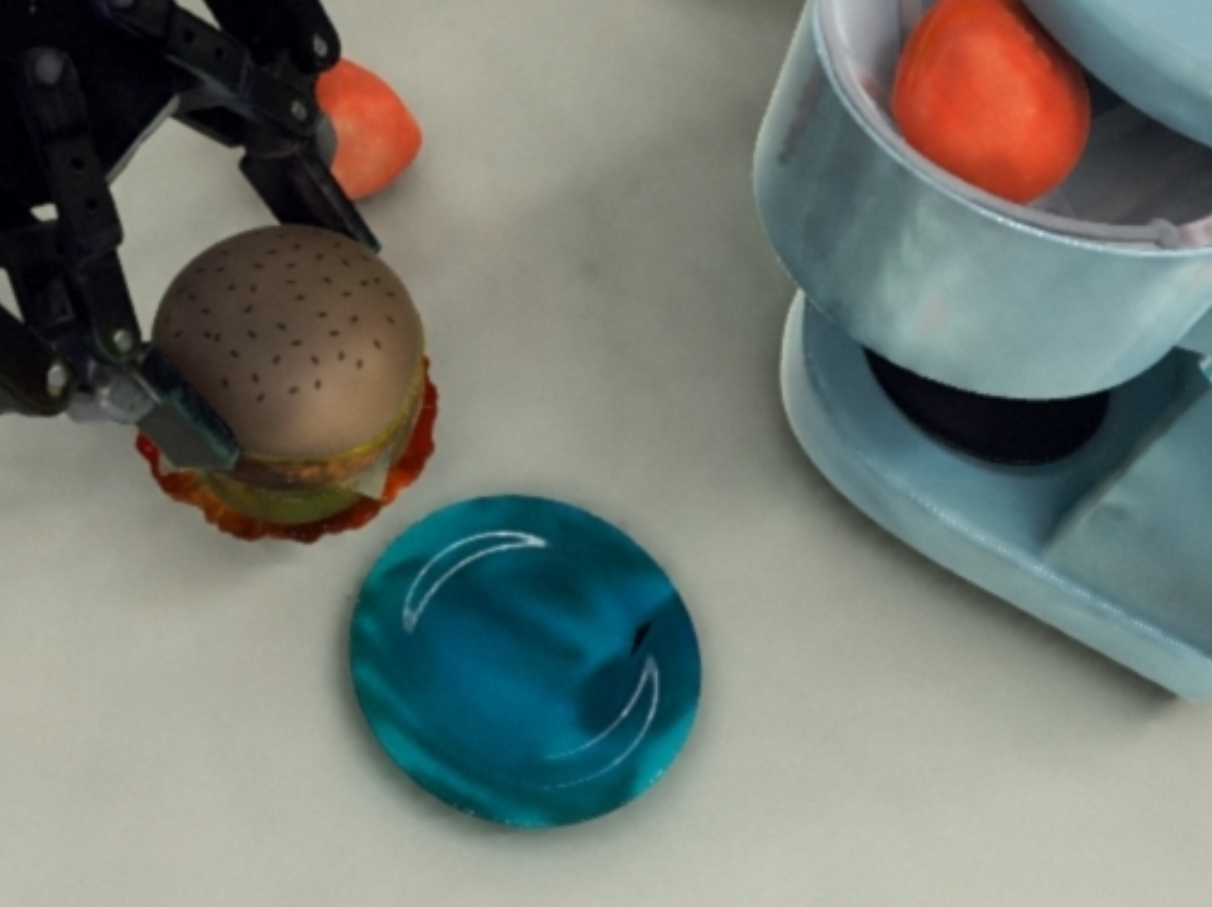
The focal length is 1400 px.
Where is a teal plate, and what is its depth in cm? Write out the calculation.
Pixel: (529, 629)
Edge pixels: (398, 535), (650, 786)
Size in the image = sqrt((650 - 398)**2 + (786 - 535)**2) = 356 px
True size ~ 10.5 cm
Distance = focal length * true size / size in the image = 1400 * 10.5 / 356 = 41.3 cm
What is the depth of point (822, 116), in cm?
29.4
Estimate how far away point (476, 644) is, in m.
0.412
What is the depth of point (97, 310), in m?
0.295
